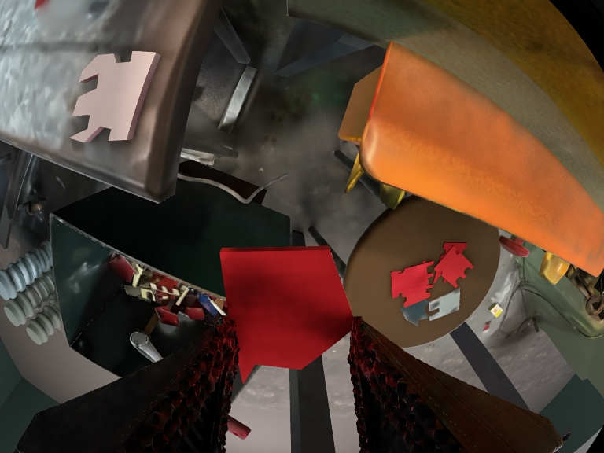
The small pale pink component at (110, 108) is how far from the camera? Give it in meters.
The distance from the camera to the small pale pink component at (110, 108) is 0.099 meters.

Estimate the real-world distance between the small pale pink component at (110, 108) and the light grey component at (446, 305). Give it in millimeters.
The actual distance between the small pale pink component at (110, 108) and the light grey component at (446, 305) is close to 524 millimeters.

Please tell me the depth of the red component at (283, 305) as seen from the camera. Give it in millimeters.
The estimated depth of the red component at (283, 305) from the camera is 85 millimeters.

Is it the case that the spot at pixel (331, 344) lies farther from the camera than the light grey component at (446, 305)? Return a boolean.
False

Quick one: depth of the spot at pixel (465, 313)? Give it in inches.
Measured from the camera, the spot at pixel (465, 313) is 17.0 inches away.

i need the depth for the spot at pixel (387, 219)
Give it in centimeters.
The range from the camera to the spot at pixel (387, 219) is 35.6 centimeters.

